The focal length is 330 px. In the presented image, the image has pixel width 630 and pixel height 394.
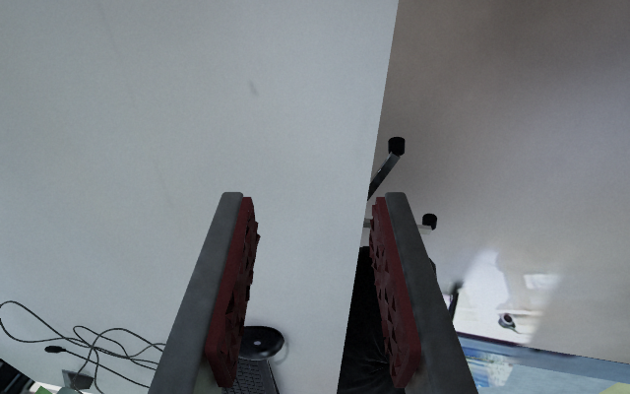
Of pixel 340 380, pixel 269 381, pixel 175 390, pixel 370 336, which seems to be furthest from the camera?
pixel 340 380

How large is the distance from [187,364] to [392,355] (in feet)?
0.129

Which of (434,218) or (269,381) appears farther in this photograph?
(434,218)

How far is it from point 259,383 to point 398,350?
63.1 cm

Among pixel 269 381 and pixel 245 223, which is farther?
pixel 269 381

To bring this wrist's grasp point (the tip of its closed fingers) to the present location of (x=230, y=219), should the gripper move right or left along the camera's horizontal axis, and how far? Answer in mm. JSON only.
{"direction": "left", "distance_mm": 19}

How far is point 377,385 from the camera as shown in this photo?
1031mm

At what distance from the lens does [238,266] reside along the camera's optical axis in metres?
0.069

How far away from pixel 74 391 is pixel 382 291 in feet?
4.743

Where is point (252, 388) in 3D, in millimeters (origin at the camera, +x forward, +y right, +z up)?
(625, -118, -360)

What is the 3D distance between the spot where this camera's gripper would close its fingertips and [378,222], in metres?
0.019

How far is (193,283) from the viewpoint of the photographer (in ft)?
0.210

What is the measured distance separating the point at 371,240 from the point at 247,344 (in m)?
0.442

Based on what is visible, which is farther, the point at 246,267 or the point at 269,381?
the point at 269,381

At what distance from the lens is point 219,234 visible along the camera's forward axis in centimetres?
7.4

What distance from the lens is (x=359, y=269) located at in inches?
27.18

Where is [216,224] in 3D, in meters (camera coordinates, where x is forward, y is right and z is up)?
(0.076, -0.023, -0.006)

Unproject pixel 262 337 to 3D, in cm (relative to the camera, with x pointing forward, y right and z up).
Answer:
(46.7, -7.4, -19.8)

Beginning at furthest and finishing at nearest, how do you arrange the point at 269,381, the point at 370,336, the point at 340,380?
the point at 340,380, the point at 370,336, the point at 269,381

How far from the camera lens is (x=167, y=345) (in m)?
0.055

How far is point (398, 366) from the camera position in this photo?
0.205 ft

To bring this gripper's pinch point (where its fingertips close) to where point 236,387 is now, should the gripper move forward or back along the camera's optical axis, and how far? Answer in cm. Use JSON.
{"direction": "forward", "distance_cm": 54.1}

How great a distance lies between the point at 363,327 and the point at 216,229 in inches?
32.66

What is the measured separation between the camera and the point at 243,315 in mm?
75

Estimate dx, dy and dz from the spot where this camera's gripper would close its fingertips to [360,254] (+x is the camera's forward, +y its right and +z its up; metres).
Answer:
(0.602, 0.096, -0.114)

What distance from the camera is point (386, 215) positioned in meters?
0.079

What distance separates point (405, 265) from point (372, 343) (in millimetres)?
892
